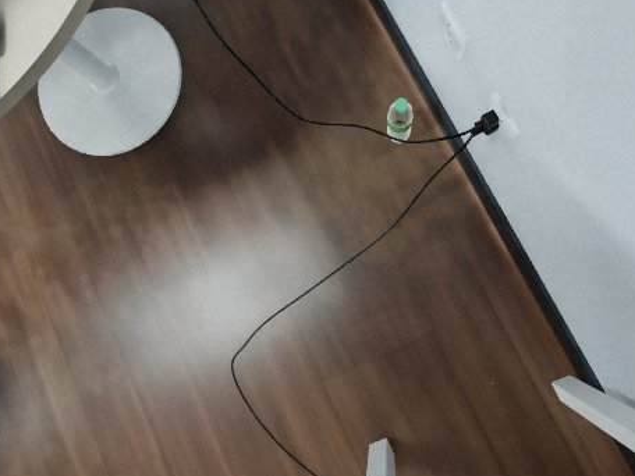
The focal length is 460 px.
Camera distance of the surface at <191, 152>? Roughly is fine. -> 137 cm
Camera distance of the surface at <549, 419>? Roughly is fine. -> 118 cm
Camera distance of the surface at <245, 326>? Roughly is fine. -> 131 cm
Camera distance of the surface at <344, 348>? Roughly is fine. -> 127 cm
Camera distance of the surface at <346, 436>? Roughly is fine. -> 125 cm
